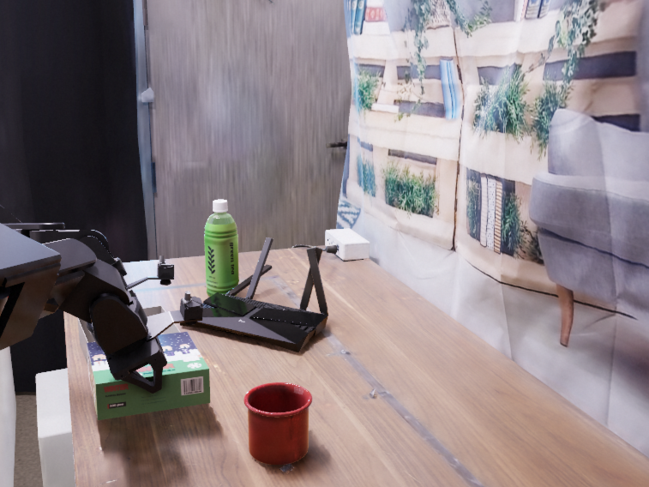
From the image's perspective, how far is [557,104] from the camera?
1086 millimetres

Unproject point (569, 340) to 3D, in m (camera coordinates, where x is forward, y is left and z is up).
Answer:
(1.198, -0.388, -0.154)

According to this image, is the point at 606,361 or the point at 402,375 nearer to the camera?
the point at 606,361

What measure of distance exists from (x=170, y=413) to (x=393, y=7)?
3.337 feet

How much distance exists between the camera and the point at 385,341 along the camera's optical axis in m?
1.406

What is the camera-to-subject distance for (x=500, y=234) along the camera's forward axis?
1303 millimetres

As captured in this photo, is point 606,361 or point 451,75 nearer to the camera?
point 606,361

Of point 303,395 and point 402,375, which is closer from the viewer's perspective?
point 303,395

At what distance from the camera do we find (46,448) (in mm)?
2233

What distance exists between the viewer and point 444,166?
1555 mm

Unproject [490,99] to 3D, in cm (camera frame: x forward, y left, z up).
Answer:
(135.3, -29.7, 25.8)

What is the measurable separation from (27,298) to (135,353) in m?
0.265

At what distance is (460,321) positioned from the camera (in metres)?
1.498

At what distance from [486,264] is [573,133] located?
36.4 cm

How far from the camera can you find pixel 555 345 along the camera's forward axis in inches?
48.44

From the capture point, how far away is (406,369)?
1.292 metres

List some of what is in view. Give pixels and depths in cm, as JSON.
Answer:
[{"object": "white power box", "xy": [356, 249], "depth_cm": 187.9}, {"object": "green bottle", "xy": [220, 256], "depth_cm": 157.3}, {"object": "red cup", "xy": [271, 429], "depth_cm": 99.0}, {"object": "black wireless router", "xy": [224, 315], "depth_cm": 144.7}]

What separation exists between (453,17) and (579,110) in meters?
0.481
